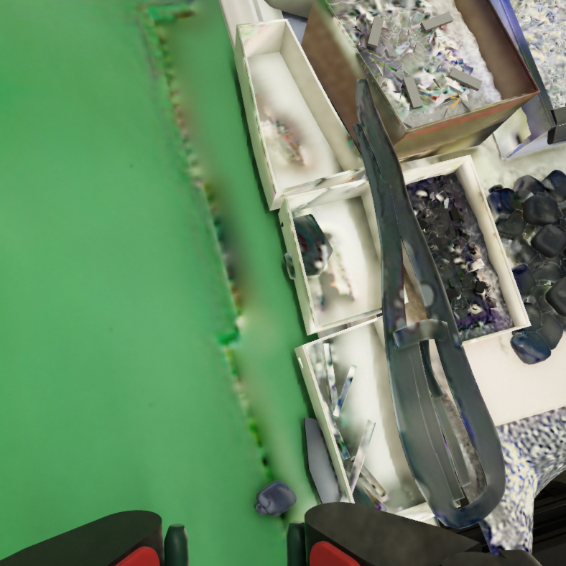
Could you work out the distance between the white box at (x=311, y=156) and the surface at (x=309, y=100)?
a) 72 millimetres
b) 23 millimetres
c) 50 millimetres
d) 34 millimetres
c) 50 millimetres
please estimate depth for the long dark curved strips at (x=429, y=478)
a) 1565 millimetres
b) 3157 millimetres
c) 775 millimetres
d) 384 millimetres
d) 384 millimetres
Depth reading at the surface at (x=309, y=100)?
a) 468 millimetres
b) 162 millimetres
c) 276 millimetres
a) 468 millimetres
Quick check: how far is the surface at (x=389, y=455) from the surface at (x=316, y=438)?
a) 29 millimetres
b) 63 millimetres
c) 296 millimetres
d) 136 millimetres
b) 63 millimetres
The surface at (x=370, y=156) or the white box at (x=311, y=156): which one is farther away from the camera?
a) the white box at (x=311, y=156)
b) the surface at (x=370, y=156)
a) the white box at (x=311, y=156)
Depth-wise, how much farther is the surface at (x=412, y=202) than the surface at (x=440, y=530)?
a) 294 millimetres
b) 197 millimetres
a) 294 millimetres
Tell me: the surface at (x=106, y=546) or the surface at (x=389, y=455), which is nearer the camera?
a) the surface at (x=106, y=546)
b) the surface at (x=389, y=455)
a) the surface at (x=106, y=546)
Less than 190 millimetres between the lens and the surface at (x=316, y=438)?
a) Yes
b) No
b) No
